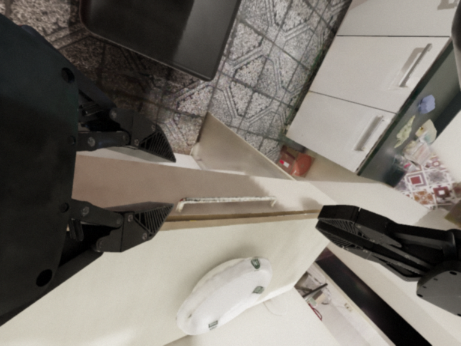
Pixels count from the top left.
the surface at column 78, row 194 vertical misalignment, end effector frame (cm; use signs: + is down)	1.3
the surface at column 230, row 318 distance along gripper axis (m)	0.265
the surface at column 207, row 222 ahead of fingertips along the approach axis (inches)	4.5
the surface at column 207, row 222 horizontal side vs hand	right
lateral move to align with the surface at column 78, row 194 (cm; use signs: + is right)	-12.6
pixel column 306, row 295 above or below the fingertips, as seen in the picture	below
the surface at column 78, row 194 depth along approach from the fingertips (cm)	3.2
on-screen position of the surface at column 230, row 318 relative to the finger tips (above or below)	below
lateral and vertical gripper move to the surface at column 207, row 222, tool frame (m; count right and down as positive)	0.018, 0.058
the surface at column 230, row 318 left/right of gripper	right
